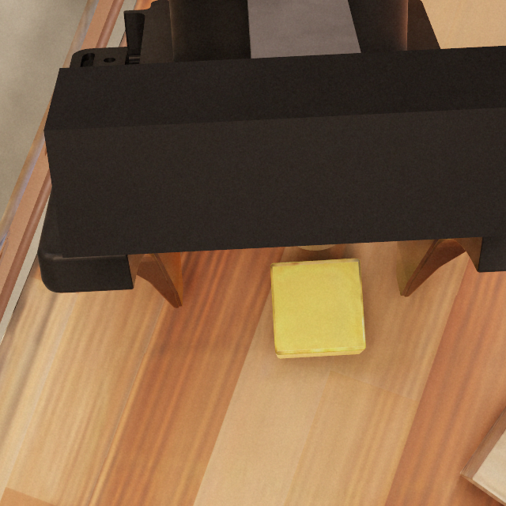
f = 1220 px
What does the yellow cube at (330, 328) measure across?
28 mm
